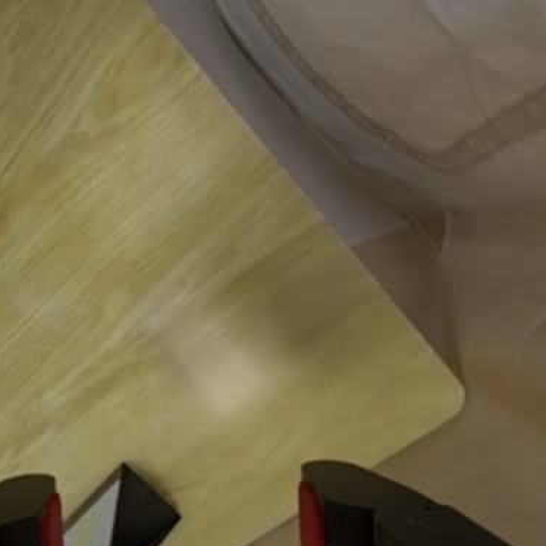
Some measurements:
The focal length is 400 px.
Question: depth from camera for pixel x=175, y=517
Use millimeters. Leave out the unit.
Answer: 367

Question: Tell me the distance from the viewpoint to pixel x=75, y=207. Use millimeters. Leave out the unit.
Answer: 375

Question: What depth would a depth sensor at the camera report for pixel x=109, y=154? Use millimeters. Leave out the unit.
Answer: 380

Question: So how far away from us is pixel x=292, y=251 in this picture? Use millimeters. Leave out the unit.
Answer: 393

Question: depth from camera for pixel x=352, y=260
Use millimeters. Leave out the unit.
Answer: 397

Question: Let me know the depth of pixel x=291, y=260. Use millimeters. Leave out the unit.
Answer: 392

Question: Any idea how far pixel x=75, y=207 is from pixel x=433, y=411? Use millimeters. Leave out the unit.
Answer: 383

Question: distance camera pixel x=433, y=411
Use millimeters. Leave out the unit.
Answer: 399

